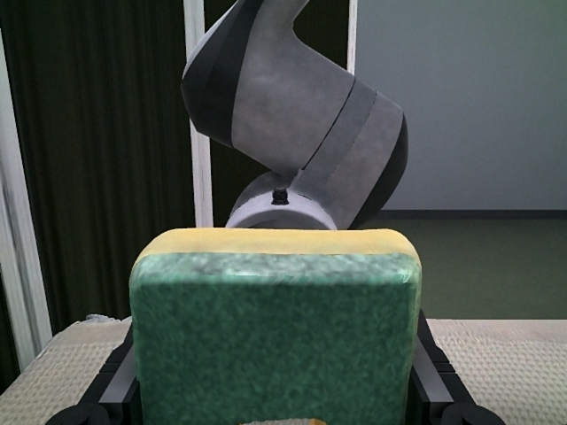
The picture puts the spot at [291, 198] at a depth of thirty centimetres.
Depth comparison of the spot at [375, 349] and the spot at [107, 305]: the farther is the spot at [107, 305].
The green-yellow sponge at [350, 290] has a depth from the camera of nine centimetres.
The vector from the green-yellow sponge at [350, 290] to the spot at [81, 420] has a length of six centimetres.
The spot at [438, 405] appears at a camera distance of nine centimetres.
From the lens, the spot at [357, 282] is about nine centimetres away.
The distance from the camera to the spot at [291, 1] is twenty-nine centimetres.
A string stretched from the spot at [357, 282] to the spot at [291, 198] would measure twenty centimetres.
